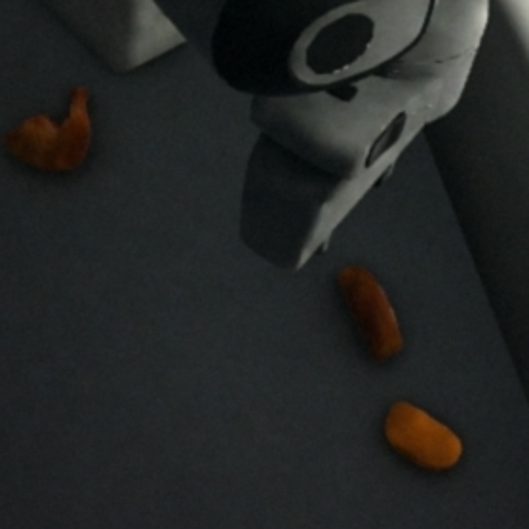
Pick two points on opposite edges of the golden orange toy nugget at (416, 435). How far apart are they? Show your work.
Physical size ≈ 4.7 cm
Edges: (388, 416), (456, 462)
Size in pixels = √((456 − 388)² + (462 − 416)²) = 82 px
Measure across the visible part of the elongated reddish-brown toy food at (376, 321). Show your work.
Physical size ≈ 6.4 cm
Edges: (351, 266), (392, 355)
Size in pixels = √((392 − 351)² + (355 − 266)²) = 98 px
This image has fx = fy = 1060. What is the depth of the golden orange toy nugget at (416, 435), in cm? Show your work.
Depth = focal length × physical size ÷ size in pixels = 1060 × 4.7 ÷ 82 = 60.8 cm
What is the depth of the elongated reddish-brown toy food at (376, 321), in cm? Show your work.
Depth = focal length × physical size ÷ size in pixels = 1060 × 6.4 ÷ 98 = 69.2 cm
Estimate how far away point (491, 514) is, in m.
0.612
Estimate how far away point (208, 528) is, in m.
0.569
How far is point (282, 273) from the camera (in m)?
0.681
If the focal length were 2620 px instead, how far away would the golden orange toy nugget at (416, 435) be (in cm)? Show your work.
Depth = focal length × physical size ÷ size in pixels = 2620 × 4.7 ÷ 82 = 150.2 cm
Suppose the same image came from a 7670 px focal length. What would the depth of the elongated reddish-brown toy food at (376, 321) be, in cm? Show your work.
Depth = focal length × physical size ÷ size in pixels = 7670 × 6.4 ÷ 98 = 500.9 cm
